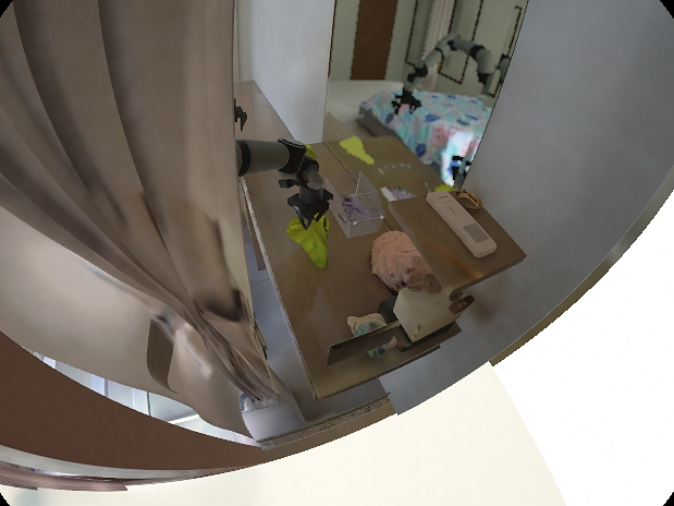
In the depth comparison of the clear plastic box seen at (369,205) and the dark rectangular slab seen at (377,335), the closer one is the dark rectangular slab.
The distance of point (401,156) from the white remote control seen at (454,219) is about 357 millimetres.
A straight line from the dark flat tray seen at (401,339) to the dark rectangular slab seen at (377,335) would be 245 millimetres long.
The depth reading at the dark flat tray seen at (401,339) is 621 millimetres.
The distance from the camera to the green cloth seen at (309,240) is 750 millimetres.
